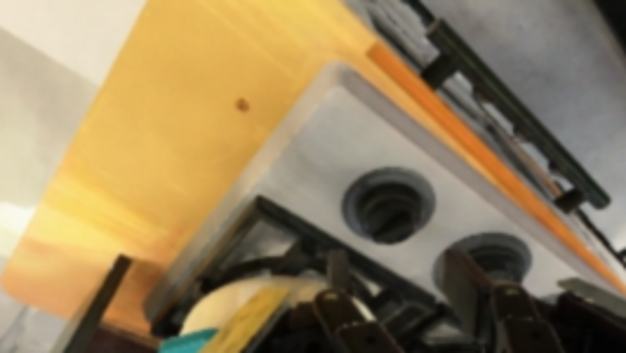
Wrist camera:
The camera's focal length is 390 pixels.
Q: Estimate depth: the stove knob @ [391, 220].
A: 19.1 centimetres.
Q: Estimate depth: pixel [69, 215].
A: 23.9 centimetres.
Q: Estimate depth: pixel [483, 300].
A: 12.7 centimetres.
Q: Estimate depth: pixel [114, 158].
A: 21.6 centimetres.
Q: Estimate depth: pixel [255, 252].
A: 23.0 centimetres.
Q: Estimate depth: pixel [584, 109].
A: 79.5 centimetres.
